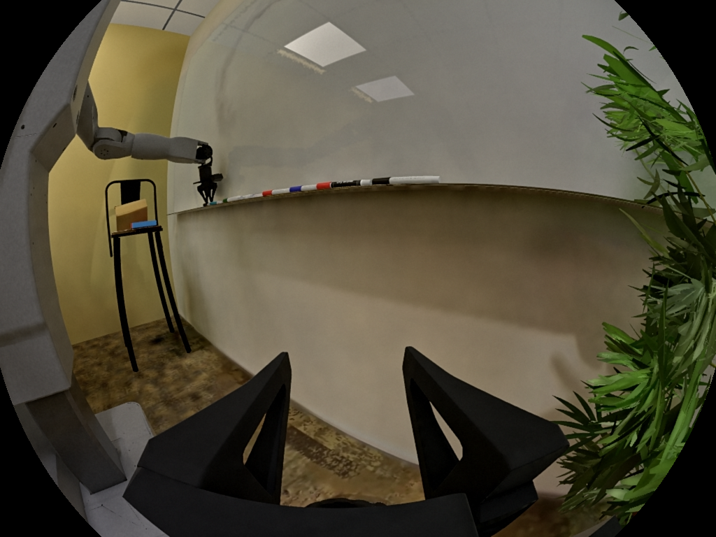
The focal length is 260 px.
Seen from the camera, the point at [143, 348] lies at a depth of 1.181 metres.
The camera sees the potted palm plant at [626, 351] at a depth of 0.179 metres.
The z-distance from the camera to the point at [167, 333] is 1.431 metres.
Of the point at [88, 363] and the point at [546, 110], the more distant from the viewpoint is the point at [88, 363].
